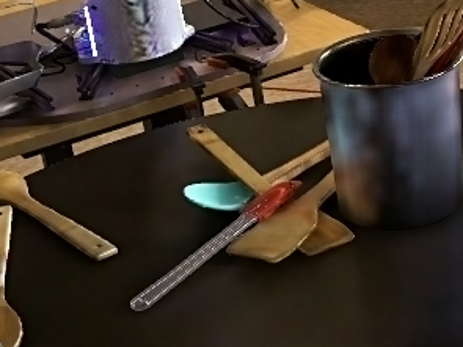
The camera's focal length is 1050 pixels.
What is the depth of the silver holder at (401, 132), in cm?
99.6
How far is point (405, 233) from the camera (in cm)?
101.8
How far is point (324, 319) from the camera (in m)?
0.908
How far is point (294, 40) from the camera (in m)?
1.657
